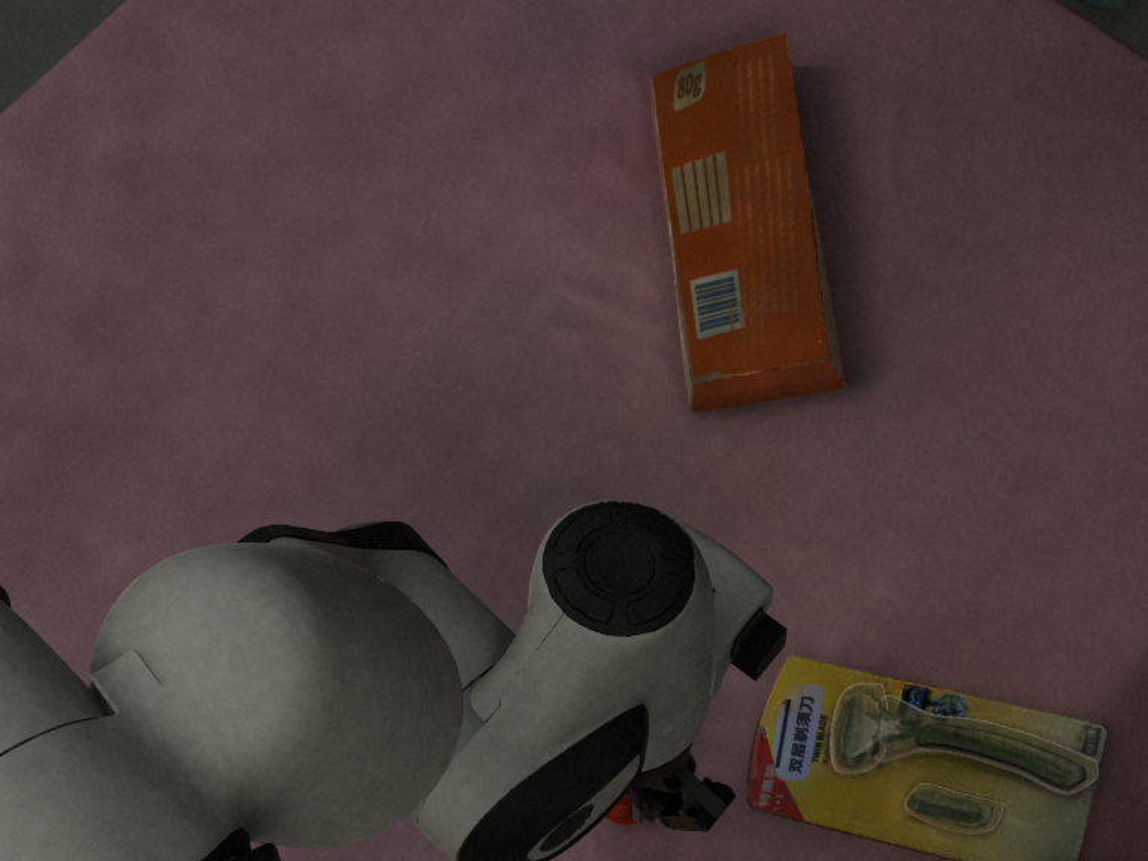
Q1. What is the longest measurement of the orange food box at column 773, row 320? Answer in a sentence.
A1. Measured end to end, the orange food box at column 773, row 320 is approximately 22 centimeters.

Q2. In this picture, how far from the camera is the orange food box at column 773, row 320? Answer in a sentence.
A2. In this image, the depth of the orange food box at column 773, row 320 is roughly 163 centimeters.

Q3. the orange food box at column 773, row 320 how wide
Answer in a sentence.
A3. To fit around the orange food box at column 773, row 320, the fingers should spread 9 centimeters.

